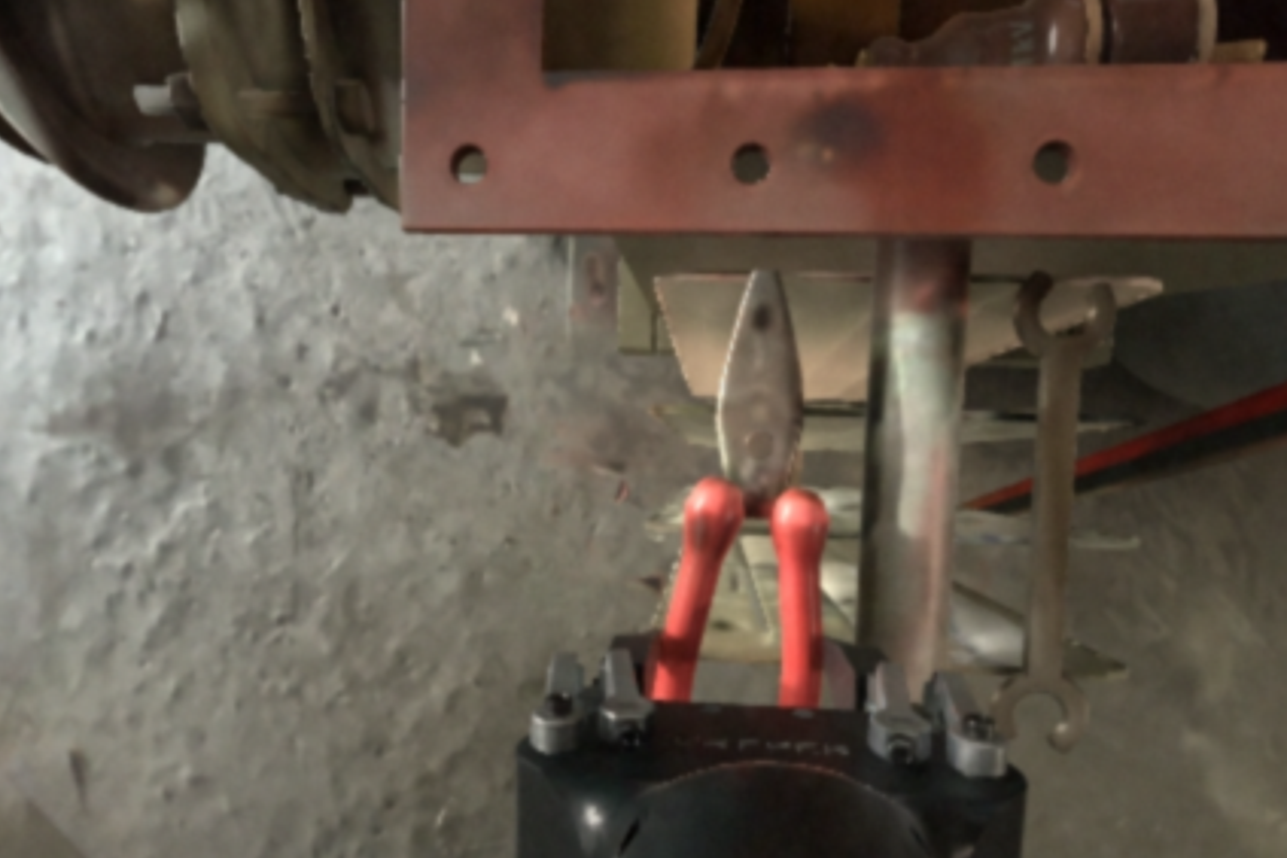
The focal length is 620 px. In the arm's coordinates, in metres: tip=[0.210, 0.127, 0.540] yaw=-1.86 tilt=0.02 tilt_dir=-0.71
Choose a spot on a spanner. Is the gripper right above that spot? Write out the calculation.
Spanner: at (1045, 546)
Going straight down, the gripper lands at: (721, 511)
Offset right in the picture ≈ 0.115 m
Offset up in the picture ≈ 0.036 m, after correcting for the viewing angle (in raw pixels, the point is below the landing spot)
Picture right, in the arm's axes = (cos(yaw), sin(yaw)) = (cos(-1.86), sin(-1.86)) = (-0.285, -0.958)
Picture up, in the arm's axes = (-sin(yaw), cos(yaw)) = (0.958, -0.285)
Move = offset right × picture right + offset up × picture up = 0.115 × (-0.285, -0.958) + 0.036 × (0.958, -0.285) = (0.002, -0.120) m
New position = tip + move = (0.210, 0.127) + (0.002, -0.120) = (0.212, 0.007) m
Length of the move = √(0.002² + (-0.120)²) = 0.120 m
Lined up (within 0.02 m)? 0.120 ≥ 0.02, so no
